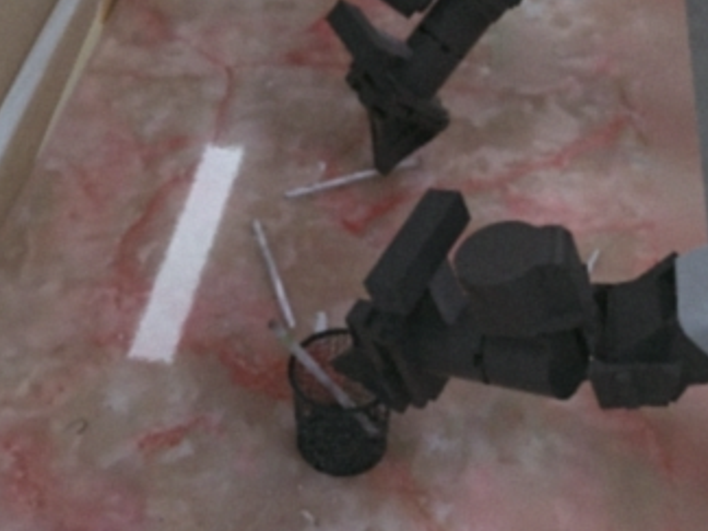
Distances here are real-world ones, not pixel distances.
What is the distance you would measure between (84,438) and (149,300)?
171 millimetres

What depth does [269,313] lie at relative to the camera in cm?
110.3

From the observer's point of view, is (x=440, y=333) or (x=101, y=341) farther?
(x=101, y=341)

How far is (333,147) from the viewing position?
1.28 m

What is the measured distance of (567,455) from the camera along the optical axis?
995 mm

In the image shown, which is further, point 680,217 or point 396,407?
point 680,217

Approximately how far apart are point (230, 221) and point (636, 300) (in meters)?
0.54

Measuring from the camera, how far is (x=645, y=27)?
145.4 cm

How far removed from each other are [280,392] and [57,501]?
8.58 inches

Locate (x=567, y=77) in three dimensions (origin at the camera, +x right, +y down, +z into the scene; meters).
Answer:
(0.242, -0.216, 1.379)

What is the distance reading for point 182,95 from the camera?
1.35 m

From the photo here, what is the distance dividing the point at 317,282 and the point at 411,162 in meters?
0.20

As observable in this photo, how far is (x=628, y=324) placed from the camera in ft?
2.45

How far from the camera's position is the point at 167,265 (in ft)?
3.76

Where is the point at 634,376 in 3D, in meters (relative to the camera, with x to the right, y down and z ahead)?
(0.169, 0.068, 0.732)

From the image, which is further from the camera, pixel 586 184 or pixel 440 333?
pixel 586 184

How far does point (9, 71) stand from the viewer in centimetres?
110.3

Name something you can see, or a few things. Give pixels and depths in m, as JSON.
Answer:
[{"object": "black mesh holder", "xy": [339, 457], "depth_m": 0.983}, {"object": "makeup brush", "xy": [274, 328], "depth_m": 0.913}]
